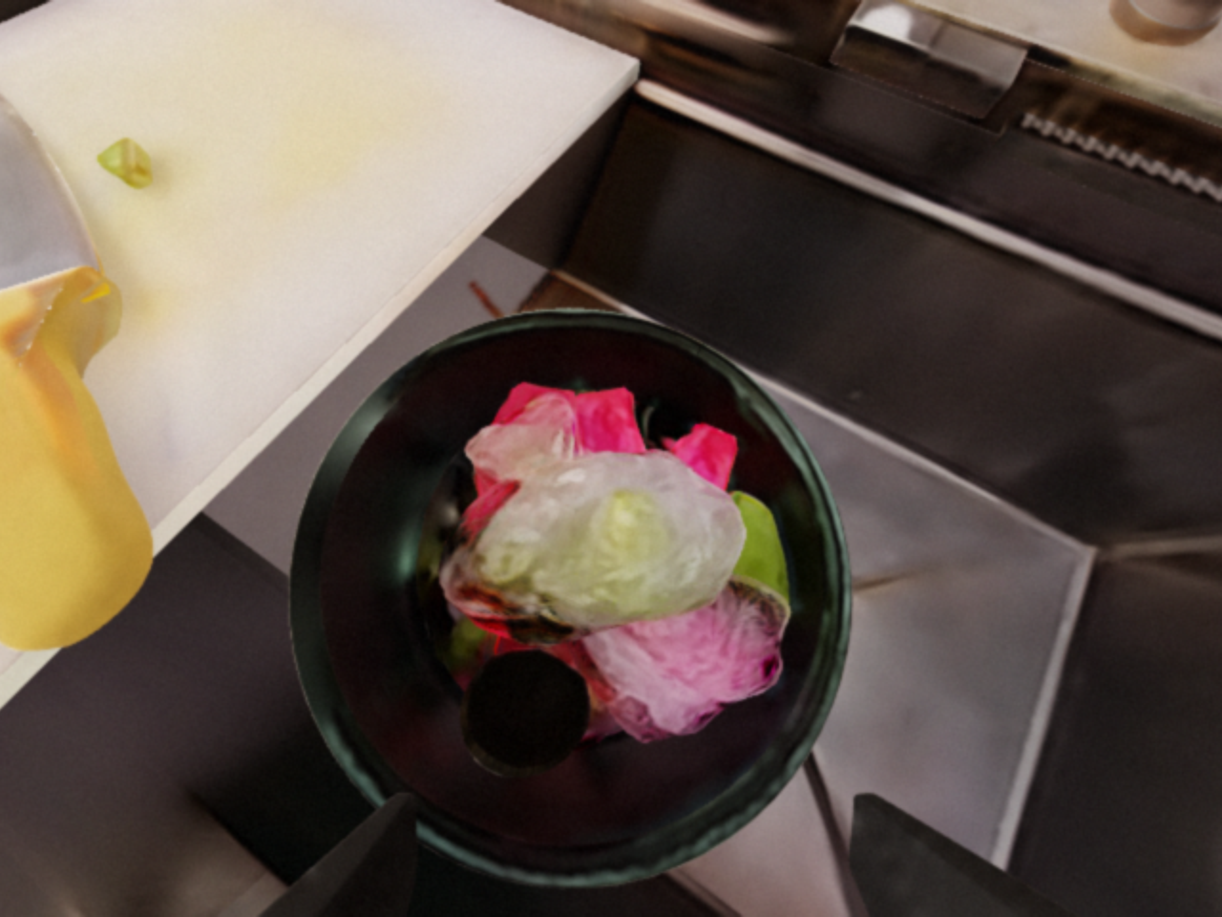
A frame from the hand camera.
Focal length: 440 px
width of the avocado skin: 5.6 cm.
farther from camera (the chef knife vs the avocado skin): The avocado skin.
